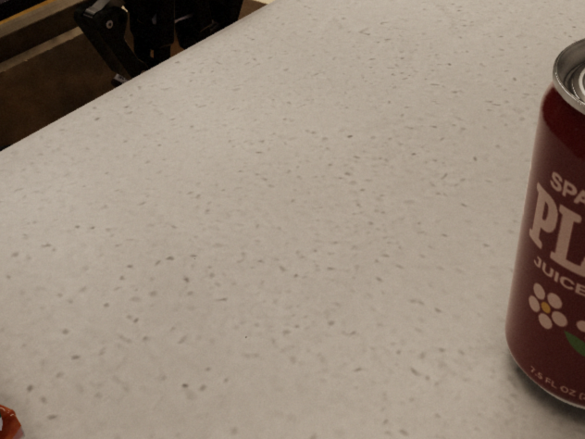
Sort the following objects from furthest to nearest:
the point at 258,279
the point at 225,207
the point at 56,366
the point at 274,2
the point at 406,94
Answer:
the point at 274,2 → the point at 406,94 → the point at 225,207 → the point at 258,279 → the point at 56,366

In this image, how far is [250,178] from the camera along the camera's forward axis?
1.232 feet

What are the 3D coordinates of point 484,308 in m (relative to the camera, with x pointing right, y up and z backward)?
(0.068, -0.032, -0.307)

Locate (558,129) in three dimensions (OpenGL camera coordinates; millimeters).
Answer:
(69, 23, -223)

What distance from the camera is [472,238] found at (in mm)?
338

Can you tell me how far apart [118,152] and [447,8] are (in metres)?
0.22

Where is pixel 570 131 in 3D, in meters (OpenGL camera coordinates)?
(0.071, 0.022, -0.219)

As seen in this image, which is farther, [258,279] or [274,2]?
[274,2]

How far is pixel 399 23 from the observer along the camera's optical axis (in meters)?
0.49

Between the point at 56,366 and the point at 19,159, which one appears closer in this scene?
the point at 56,366

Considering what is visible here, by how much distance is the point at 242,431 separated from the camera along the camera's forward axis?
0.881 feet

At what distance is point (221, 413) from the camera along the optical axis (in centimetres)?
27.4

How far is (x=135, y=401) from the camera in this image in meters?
0.28

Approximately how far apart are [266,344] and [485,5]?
29.7 centimetres

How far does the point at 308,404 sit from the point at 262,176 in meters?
0.13

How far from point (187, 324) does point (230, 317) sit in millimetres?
16

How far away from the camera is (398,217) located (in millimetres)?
351

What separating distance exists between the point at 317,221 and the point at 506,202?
0.259 ft

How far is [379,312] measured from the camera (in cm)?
30.8

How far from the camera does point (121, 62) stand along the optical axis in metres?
0.55

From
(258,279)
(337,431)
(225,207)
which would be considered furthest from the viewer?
(225,207)

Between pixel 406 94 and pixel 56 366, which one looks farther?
pixel 406 94

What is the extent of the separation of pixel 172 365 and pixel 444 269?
0.11 m
